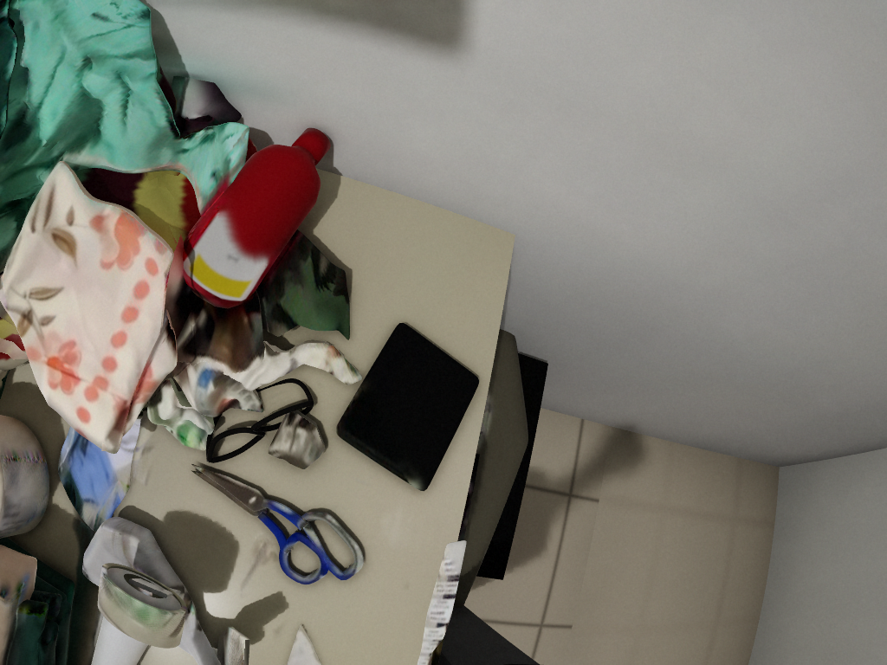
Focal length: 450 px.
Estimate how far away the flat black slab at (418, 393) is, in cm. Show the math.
Real size ≈ 14.0 cm
Endpoints: (377, 463), (444, 352)
Size in pixels = √((444 - 377)² + (463 - 352)²) = 130 px
Distance from the camera = focal length · real size / size in pixels = 450 · 14.0 / 130 = 48.5 cm
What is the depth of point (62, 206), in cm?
27.4
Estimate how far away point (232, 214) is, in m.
0.381
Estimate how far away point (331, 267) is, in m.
0.463
